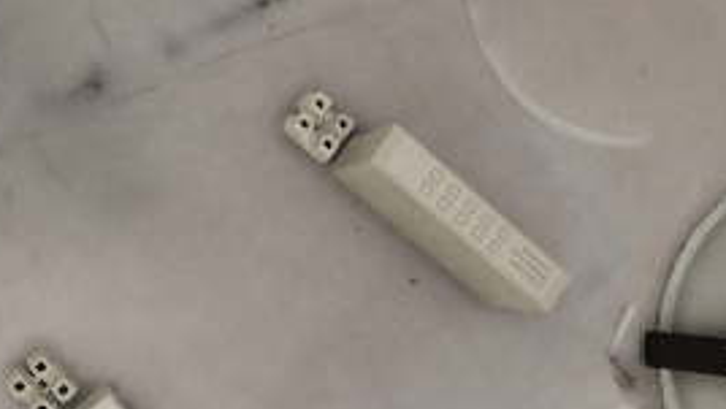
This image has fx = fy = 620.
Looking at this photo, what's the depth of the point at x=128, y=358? It's about 22.7 cm away.
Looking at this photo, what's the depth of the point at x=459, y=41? It's about 30.4 cm away.
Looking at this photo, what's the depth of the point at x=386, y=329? It's about 28.0 cm away.
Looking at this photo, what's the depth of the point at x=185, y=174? It's about 24.3 cm away.
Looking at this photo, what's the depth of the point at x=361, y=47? It's about 28.2 cm away.
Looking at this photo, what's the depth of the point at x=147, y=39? It's about 23.9 cm away.
